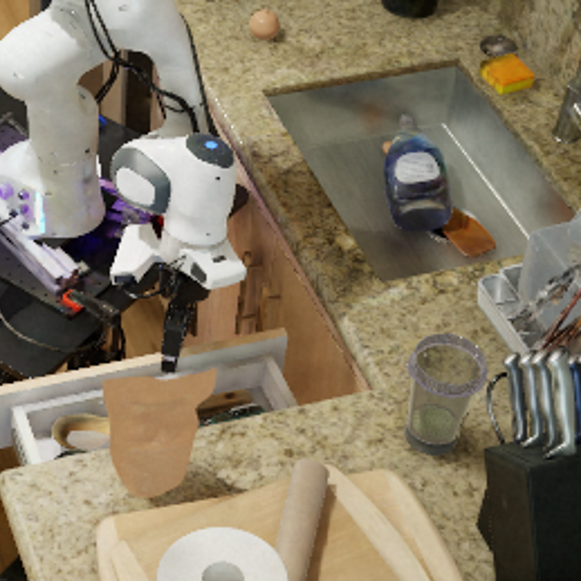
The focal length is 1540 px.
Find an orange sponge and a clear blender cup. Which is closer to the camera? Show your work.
Orange sponge: pixel (521, 75), depth ≈ 276.0 cm
Clear blender cup: pixel (454, 380), depth ≈ 213.6 cm
Comparison: 213.6 < 276.0
Closer: clear blender cup
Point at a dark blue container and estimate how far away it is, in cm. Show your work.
Pixel: (418, 155)
Endpoints: (384, 181), (448, 173)
Size in pixels = √((448 − 384)² + (181 − 173)²) = 64 px
Real size ≈ 11.4 cm
Depth = focal length × real size / size in pixels = 1540 × 11.4 / 64 = 274.3 cm
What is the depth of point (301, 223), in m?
2.49
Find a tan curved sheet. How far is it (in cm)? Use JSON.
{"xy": [149, 465], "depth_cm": 203.6}
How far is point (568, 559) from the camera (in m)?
1.89
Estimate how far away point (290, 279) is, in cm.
259.9
